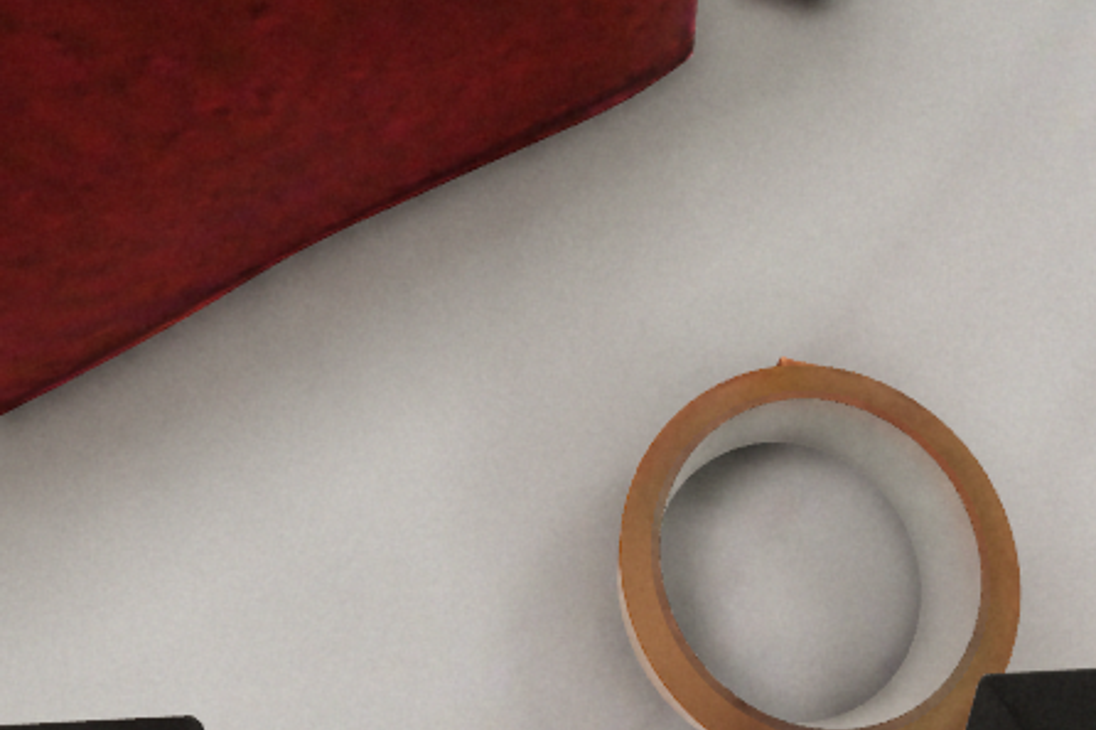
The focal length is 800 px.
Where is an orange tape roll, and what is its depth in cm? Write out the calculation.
Location: (959, 610)
Edge pixels: (634, 479), (1007, 665)
Apparent size = sqrt((1007 - 634)^2 + (665 - 479)^2) = 417 px
Real size: about 9.4 cm
Depth = focal length * real size / apparent size = 800 * 9.4 / 417 = 18.0 cm
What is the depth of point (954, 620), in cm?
19.5
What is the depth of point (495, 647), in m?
0.215
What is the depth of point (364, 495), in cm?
23.0
